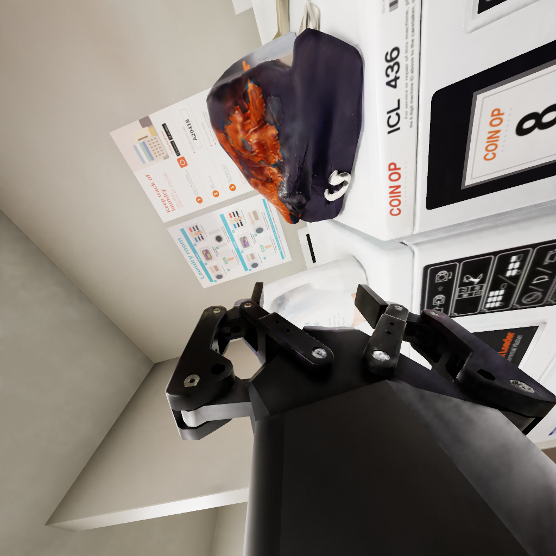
- the spot at 545,50 distance (gripper tips): 27.0 cm
- the spot at 441,96 left or right of hand: right
- claw alignment to the spot at 472,182: 18.0 cm to the right and 9.8 cm up
- Camera frame vertical offset sign from the tool axis for the spot at 441,96: up
- depth reading for the spot at 441,96: 16.0 cm
